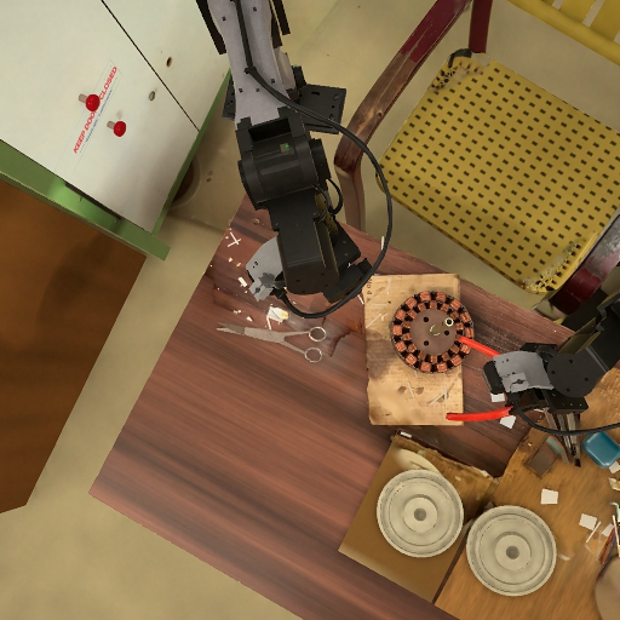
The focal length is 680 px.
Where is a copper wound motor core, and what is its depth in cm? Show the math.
Location: (412, 346)
Edges: (402, 302), (461, 361)
Size in pixels = √((461 - 402)² + (361 - 302)²) = 83 px
Physical size ≈ 13.2 cm
Distance = focal length · physical size / size in pixels = 680 · 13.2 / 83 = 108.1 cm
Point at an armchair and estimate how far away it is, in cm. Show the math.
Location: (538, 167)
Edges: (444, 234), (556, 96)
Size in pixels = √((556 - 444)² + (234 - 96)²) = 178 px
Physical size ≈ 37.3 cm
Distance = focal length · physical size / size in pixels = 680 · 37.3 / 178 = 142.5 cm
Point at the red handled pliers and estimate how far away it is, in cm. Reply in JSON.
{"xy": [468, 418], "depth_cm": 98.7}
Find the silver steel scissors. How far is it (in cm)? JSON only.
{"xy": [258, 334], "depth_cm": 115.2}
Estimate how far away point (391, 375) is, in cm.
112.0
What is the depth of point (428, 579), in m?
1.075
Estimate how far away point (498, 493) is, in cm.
107.7
